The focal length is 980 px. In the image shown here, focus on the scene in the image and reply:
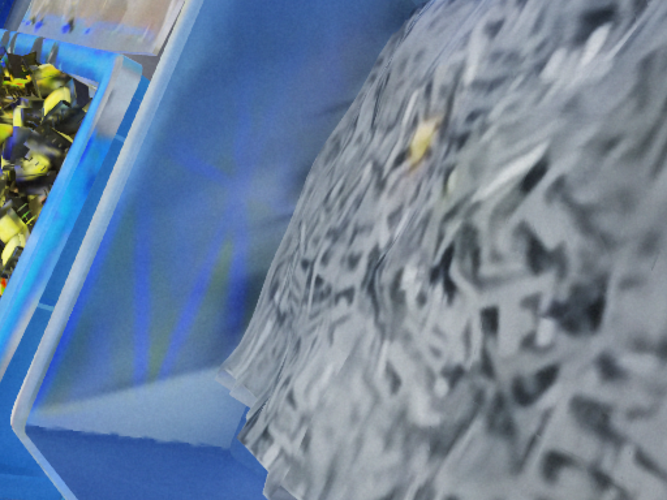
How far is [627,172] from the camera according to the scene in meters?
0.206

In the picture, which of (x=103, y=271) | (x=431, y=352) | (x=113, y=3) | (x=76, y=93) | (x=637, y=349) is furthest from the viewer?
(x=113, y=3)

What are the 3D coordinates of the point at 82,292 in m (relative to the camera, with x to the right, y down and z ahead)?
(-0.090, 0.015, 0.350)

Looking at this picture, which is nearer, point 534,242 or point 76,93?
point 534,242

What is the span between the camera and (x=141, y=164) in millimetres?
354

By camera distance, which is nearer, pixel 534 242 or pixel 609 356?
pixel 609 356

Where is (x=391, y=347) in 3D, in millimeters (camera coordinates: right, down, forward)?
(15, 26, 260)

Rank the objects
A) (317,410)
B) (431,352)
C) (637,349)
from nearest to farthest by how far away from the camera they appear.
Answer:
(637,349)
(431,352)
(317,410)

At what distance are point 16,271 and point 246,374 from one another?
14.4 centimetres

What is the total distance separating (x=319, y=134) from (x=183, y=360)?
0.102m

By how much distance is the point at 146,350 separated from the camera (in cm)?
36.4

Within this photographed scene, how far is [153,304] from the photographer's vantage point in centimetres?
36.3

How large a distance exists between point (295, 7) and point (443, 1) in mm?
68

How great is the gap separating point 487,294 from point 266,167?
16.5 cm

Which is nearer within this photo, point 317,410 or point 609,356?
point 609,356

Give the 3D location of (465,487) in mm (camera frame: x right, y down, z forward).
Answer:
(29, 52, 217)

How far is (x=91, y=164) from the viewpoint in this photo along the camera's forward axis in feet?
1.406

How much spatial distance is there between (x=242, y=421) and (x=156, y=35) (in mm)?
182

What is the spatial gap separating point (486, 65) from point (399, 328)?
0.258 feet

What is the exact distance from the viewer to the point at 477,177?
0.247 m

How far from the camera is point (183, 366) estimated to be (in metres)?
0.372

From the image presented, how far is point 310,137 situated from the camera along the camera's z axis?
38.4cm

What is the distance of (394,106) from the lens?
31.9 centimetres
